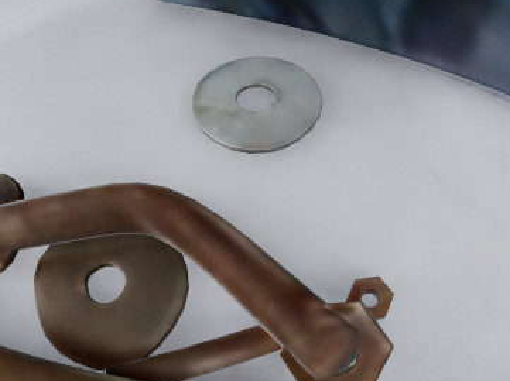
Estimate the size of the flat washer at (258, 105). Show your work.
Real size ≈ 2.7 cm
Endpoints: (192, 105), (321, 105)
Size in pixels = 321 − 192 = 129 px
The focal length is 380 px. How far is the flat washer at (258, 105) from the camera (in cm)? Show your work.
Distance = focal length × real size / size in pixels = 380 × 2.7 / 129 = 8.0 cm
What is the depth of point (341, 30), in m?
0.09
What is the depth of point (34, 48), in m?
0.09
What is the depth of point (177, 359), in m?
0.05
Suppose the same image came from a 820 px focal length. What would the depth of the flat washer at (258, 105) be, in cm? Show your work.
Distance = focal length × real size / size in pixels = 820 × 2.7 / 129 = 17.2 cm
